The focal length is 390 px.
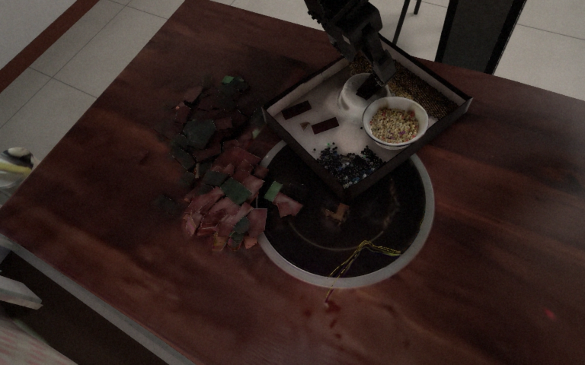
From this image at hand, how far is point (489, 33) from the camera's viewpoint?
2.825 feet

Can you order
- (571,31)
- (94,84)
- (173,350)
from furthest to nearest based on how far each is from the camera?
(94,84) > (571,31) > (173,350)

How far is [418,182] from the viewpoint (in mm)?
672

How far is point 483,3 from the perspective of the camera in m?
0.814

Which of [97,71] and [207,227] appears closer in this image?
[207,227]

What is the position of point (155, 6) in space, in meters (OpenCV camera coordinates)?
(-0.780, -1.006, 2.214)

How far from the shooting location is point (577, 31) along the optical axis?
172.7 cm

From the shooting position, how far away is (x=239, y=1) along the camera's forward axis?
2.138 meters

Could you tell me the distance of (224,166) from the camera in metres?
0.727

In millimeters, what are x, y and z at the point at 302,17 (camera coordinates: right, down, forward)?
(53, -853, 2007)

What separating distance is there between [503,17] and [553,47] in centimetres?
115.7

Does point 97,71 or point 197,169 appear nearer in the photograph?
point 197,169

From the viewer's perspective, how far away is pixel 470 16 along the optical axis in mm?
852

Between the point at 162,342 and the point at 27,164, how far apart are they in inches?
47.16

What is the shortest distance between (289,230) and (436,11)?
170.0cm

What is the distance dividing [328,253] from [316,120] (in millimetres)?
268

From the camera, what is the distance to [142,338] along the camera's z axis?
2.202 ft
